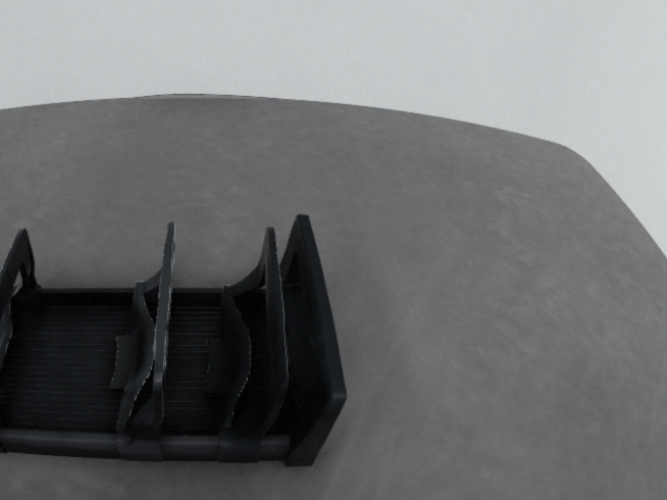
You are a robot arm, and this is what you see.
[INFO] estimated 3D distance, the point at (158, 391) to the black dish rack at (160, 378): 7 millimetres
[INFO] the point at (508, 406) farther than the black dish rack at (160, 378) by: 126 millimetres
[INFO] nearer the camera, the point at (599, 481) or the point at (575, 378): the point at (599, 481)
